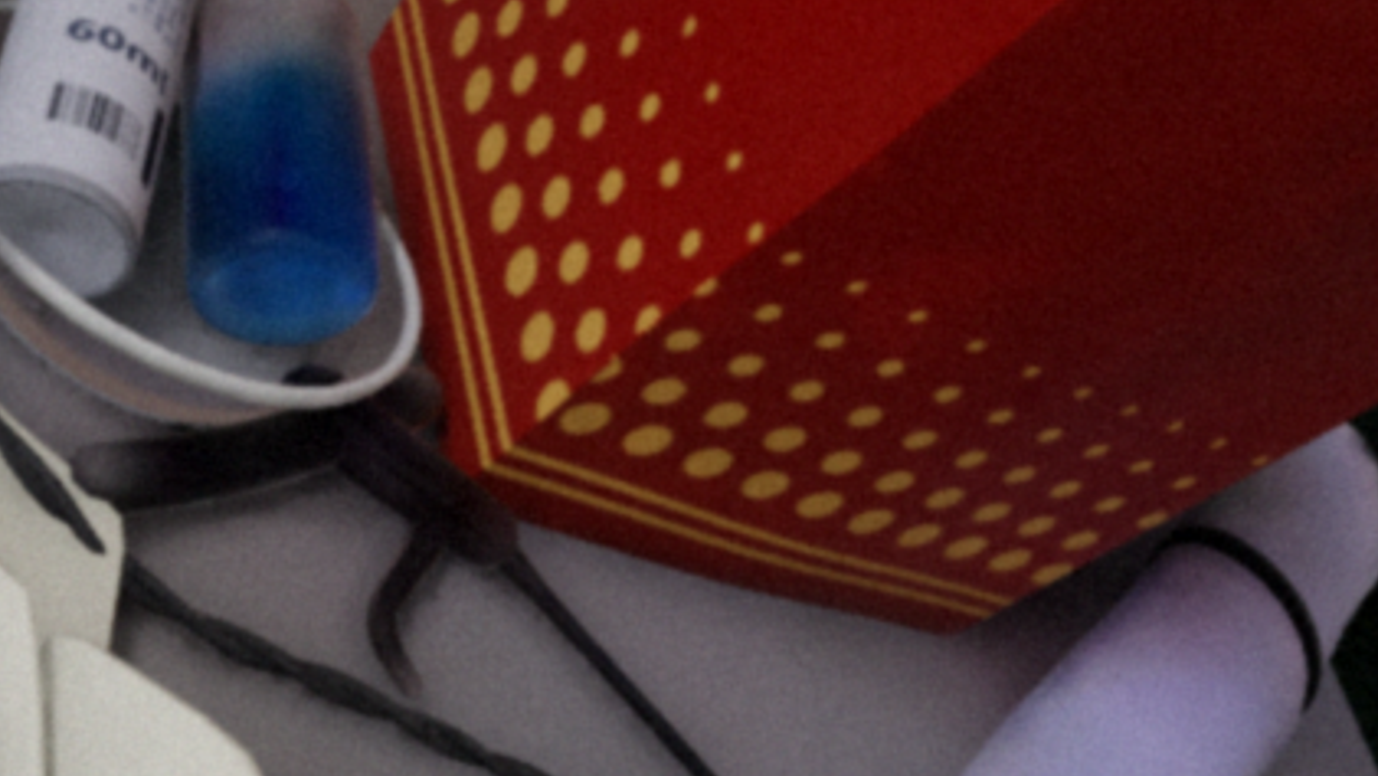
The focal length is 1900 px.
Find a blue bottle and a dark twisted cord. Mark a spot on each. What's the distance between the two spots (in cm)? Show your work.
Blue bottle: at (263, 253), depth: about 41.4 cm
Dark twisted cord: at (155, 597), depth: about 38.6 cm
Offset in the image plane: about 7.6 cm
Depth offset = 41.4 - 38.6 = 2.8 cm
Total distance = sqrt(offset in the image plane^2 + depth offset^2) = sqrt(7.6^2 + 2.8^2) = 8.1 cm
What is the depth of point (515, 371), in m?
0.458
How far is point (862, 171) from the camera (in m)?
0.381
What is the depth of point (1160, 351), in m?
0.446
